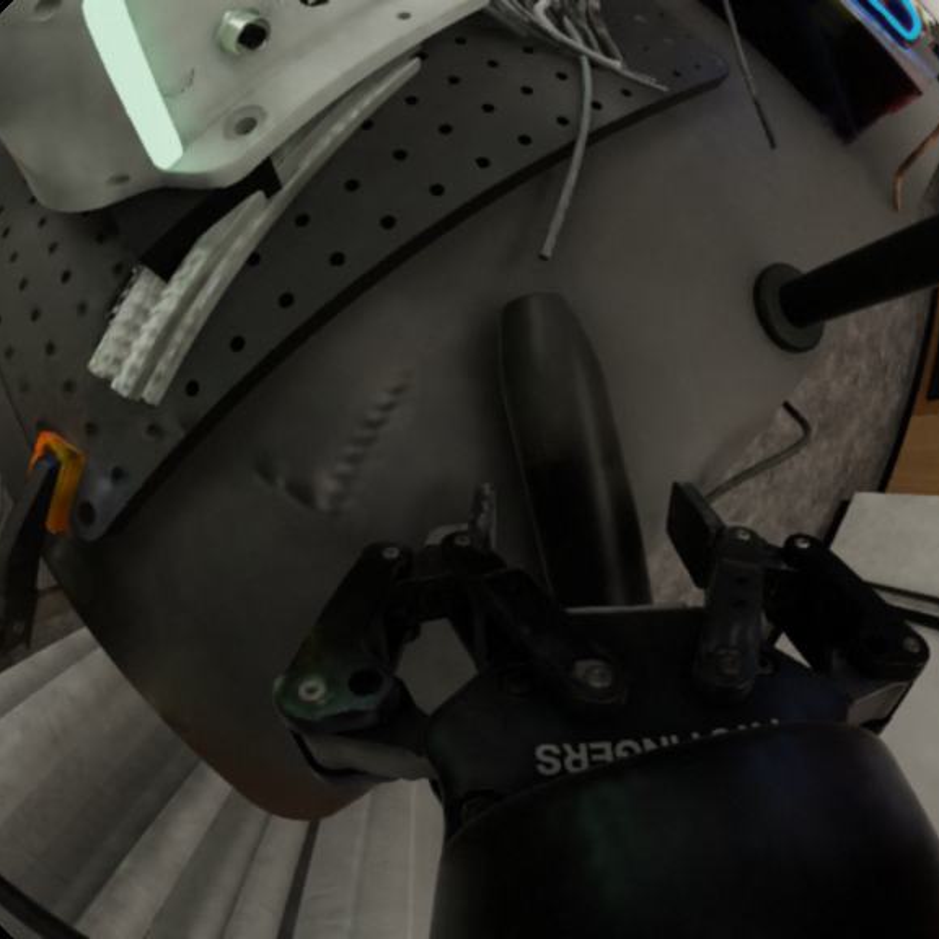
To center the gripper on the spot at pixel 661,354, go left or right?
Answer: right
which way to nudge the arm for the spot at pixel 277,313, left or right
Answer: left
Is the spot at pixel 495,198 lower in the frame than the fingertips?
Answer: no
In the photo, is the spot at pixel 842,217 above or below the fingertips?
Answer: above
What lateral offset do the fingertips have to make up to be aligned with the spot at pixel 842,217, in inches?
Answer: right by 8.1 in
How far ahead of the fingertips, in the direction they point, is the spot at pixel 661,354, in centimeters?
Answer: 5.1 cm
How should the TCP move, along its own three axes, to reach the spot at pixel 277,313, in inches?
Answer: left by 4.5 in, up by 2.8 in, forward by 0.4 in
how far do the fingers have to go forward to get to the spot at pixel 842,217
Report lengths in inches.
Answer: 5.0 in
